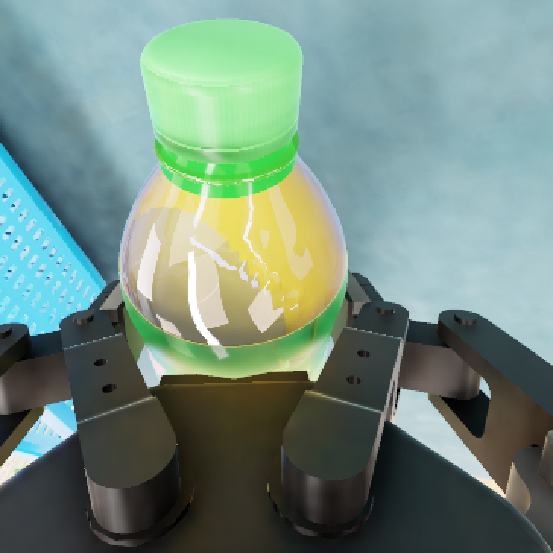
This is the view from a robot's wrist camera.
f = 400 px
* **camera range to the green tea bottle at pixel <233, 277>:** 8.5 centimeters
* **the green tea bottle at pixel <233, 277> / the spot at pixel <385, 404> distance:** 3.7 centimeters
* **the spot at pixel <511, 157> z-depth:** 15.8 centimeters
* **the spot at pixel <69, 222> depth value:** 25.2 centimeters
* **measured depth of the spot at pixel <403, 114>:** 15.4 centimeters
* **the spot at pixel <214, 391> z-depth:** 8.0 centimeters
